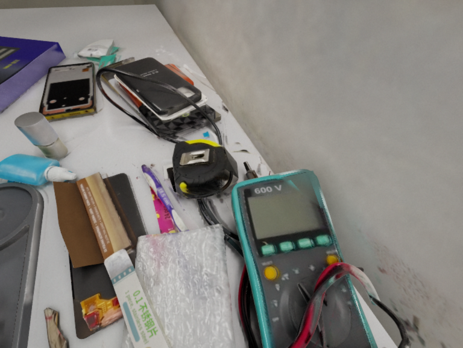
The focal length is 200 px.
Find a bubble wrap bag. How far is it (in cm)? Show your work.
Position in the image: (198, 284)
Opposite edges: (144, 293), (229, 285)
Size in pixels = sqrt((229 - 144)^2 + (293 - 285)^2) = 85 px
True size: about 7.6 cm
Depth = focal length * true size / size in pixels = 200 * 7.6 / 85 = 17.9 cm
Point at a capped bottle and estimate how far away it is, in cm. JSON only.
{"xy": [56, 149], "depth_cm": 25.9}
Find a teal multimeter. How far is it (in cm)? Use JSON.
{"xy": [308, 310], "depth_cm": 13.5}
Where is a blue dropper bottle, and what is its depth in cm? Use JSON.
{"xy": [19, 170], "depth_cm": 23.2}
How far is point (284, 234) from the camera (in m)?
0.171
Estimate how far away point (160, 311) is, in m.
0.171
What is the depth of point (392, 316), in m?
0.140
